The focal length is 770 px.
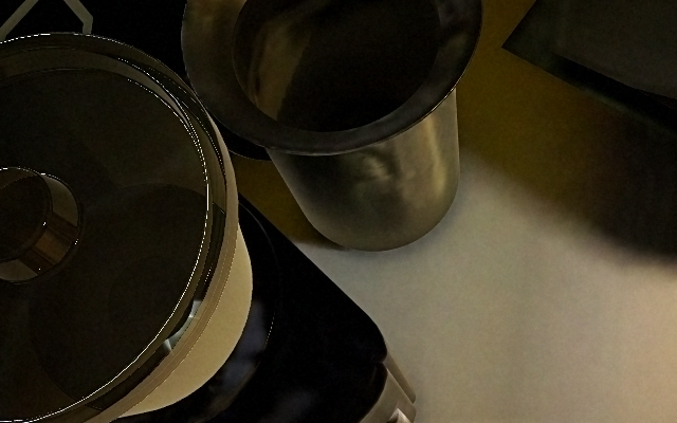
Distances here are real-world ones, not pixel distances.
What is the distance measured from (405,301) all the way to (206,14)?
0.212 m

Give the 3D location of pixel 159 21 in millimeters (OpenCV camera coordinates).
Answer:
(-89, -94, 381)

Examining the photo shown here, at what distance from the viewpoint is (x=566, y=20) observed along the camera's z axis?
0.438 m

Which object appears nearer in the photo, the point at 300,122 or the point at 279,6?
the point at 279,6

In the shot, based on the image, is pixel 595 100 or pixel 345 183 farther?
pixel 595 100

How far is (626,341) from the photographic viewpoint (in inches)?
17.17

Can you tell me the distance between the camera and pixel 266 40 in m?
0.392

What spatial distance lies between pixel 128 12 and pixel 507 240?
9.99 inches

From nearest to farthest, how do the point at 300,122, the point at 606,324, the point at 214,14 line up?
the point at 214,14, the point at 606,324, the point at 300,122

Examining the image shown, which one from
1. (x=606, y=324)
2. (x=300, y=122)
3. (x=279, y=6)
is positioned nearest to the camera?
(x=279, y=6)

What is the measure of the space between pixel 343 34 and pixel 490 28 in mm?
137

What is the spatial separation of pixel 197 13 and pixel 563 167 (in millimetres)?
251

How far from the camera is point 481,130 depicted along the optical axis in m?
0.494

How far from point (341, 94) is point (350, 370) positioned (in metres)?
0.240

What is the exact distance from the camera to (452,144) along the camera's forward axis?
40.7cm

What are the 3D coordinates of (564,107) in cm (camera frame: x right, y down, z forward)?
(14.4, -6.7, 49.0)

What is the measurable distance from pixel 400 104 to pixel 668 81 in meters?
0.160

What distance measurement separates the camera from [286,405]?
28.6 centimetres

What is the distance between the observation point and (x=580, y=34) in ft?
1.447

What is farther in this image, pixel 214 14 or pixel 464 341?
pixel 464 341

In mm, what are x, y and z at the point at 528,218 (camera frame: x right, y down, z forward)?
(116, 4, 470)

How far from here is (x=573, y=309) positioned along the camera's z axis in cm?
44.7

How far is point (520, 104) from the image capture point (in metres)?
0.496
